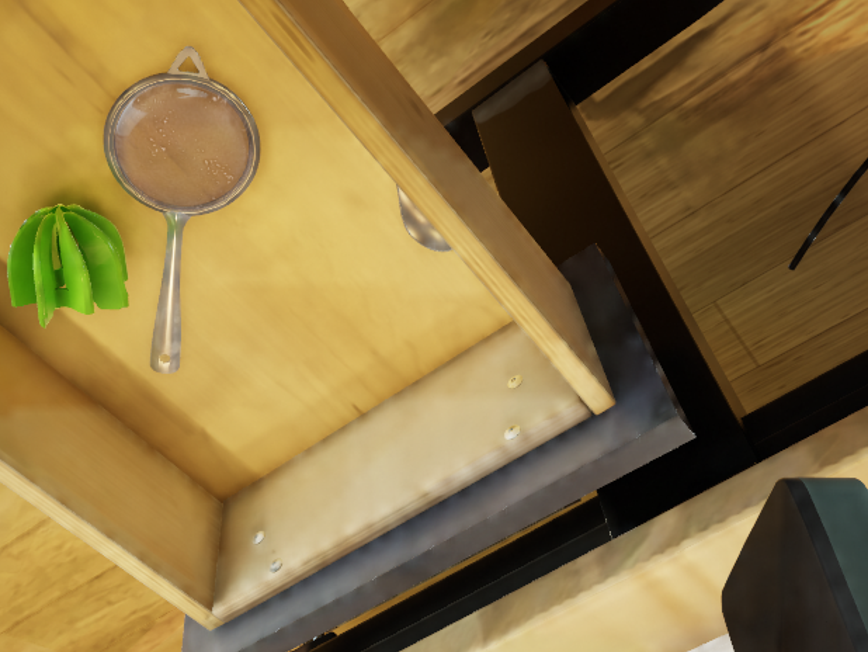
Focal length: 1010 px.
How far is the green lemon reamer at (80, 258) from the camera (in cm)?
49.2
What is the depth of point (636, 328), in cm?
51.8
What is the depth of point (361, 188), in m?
0.516
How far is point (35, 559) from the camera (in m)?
1.559
